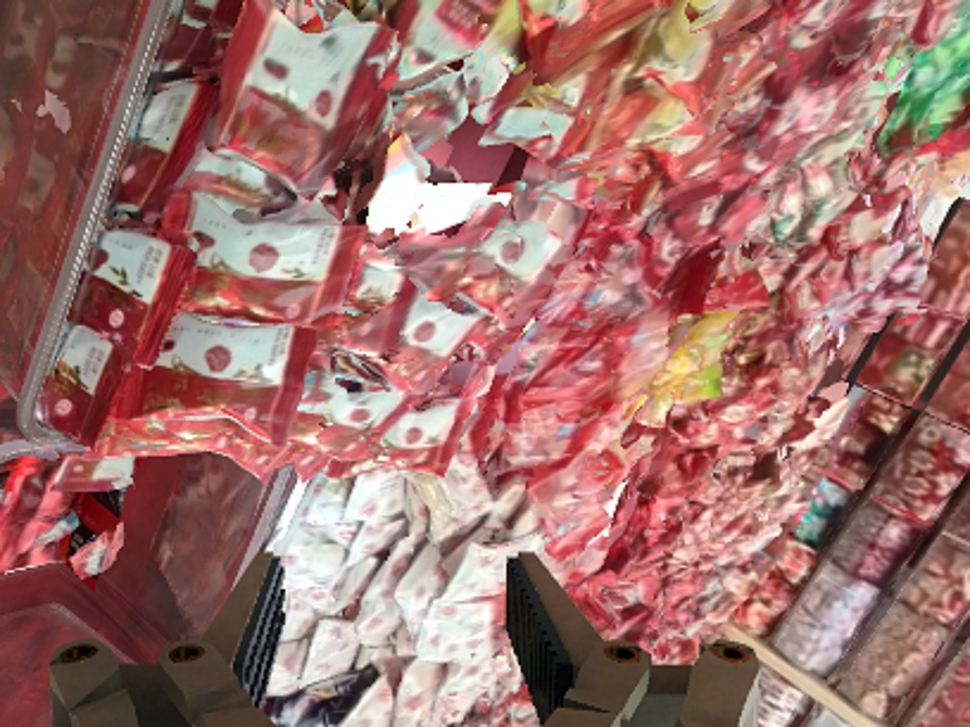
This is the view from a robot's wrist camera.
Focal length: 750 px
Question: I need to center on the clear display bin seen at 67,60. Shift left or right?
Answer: left

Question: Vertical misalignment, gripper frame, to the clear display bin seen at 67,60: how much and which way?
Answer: 15.6 centimetres up

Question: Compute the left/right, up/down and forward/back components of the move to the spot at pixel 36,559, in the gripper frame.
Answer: 21.8 centimetres left, 9.6 centimetres down, 26.5 centimetres forward

